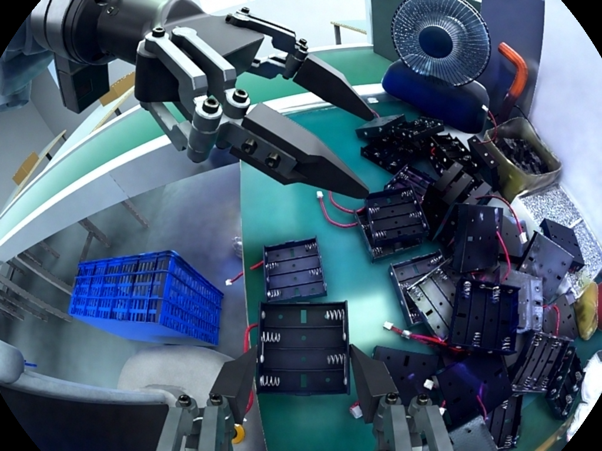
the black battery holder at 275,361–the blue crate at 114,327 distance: 94.3 cm.
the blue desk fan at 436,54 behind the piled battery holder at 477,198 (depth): 8.6 cm.
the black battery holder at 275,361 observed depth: 14.2 cm.
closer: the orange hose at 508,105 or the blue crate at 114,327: The orange hose.
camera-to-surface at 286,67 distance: 13.3 cm.
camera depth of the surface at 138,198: 157.6 cm.
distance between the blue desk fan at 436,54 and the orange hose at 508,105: 15.9 cm.
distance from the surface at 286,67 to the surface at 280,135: 9.4 cm.
